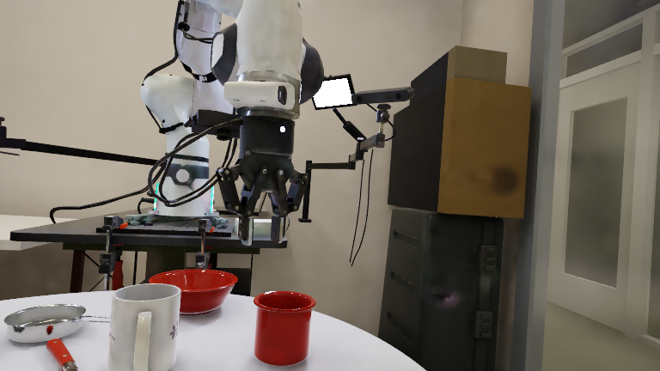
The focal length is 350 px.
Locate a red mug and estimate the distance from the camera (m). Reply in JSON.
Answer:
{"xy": [289, 343], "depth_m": 0.491}

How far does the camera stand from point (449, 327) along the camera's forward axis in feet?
4.93

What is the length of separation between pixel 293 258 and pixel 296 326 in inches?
62.76

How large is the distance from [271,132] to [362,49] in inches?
73.05

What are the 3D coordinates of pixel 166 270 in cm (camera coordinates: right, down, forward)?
(-41.3, 21.3, 89.4)

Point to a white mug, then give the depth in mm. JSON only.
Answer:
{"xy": [147, 327], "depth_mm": 410}

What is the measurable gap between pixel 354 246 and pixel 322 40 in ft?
4.06

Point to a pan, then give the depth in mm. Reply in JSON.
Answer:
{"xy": [33, 322], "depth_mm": 570}

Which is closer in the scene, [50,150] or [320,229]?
[50,150]

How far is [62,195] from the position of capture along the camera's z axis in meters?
1.88

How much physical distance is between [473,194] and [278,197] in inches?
44.24

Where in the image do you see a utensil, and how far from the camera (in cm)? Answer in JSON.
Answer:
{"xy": [67, 360], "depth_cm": 44.6}

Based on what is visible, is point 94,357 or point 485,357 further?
point 485,357

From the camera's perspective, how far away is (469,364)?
1517mm

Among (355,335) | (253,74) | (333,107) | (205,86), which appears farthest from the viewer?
(333,107)

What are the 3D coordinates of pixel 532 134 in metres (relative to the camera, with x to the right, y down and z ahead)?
(0.865, -0.219, 1.516)

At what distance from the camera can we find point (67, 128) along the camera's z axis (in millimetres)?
1887

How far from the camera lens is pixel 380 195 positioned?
2145 mm

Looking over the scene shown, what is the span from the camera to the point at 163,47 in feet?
6.44

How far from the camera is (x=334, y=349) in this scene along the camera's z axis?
55.6cm

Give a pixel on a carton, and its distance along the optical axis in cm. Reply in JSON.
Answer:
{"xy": [467, 58], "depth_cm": 142.6}

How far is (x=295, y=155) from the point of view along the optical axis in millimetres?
2069
